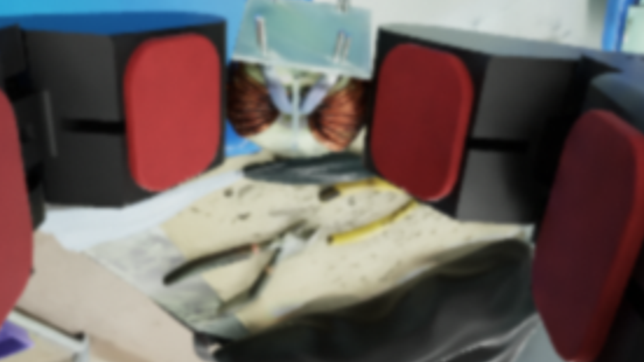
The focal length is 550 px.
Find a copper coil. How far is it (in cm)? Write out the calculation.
Location: (290, 80)
Opposite edges: (231, 56), (370, 56)
Size in the image = 370 - 231 = 139 px
Actual size ≈ 3.5 cm
Distance from the camera = focal length × actual size / size in the image = 550 × 3.5 / 139 = 13.8 cm
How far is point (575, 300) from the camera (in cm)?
7.7
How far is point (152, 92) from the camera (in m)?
0.117
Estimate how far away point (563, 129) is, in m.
0.111
